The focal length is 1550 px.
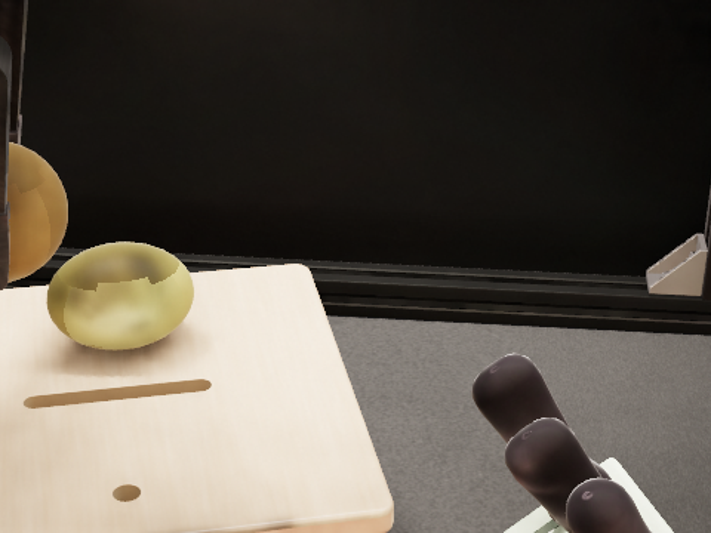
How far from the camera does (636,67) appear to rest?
70.4 centimetres

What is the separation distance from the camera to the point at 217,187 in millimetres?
751

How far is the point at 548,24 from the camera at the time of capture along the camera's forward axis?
2.287 ft

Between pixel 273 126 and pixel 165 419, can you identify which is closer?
pixel 165 419

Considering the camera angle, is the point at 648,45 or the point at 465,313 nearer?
the point at 648,45

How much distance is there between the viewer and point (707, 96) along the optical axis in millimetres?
708

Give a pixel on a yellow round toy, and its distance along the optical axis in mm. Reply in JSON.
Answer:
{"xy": [142, 307], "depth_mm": 502}

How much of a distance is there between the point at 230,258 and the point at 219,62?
101mm

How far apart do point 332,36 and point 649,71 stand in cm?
14.6

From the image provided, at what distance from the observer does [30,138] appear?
0.745m

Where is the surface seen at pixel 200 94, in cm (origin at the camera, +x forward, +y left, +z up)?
(72.7, 7.3, 8.1)

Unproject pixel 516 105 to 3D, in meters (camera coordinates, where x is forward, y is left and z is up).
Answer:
(0.718, -0.075, 0.075)

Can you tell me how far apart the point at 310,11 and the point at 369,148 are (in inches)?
2.88

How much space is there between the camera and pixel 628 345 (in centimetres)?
73.3

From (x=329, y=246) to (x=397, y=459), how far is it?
0.150 meters

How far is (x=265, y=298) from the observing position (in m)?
0.553

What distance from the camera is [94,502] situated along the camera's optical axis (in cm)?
45.0
